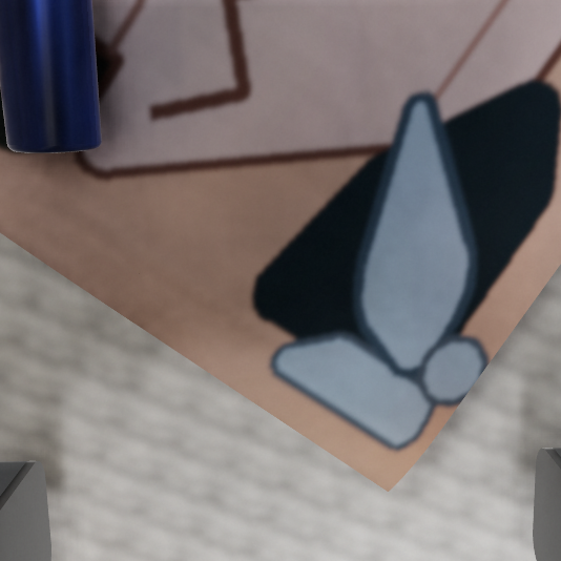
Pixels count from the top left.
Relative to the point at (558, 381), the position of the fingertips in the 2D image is lower.
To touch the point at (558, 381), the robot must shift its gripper 5.0 cm right, 1.8 cm up and 0.7 cm forward.
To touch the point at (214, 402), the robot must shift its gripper 1.4 cm left, 1.4 cm up and 0.7 cm forward.
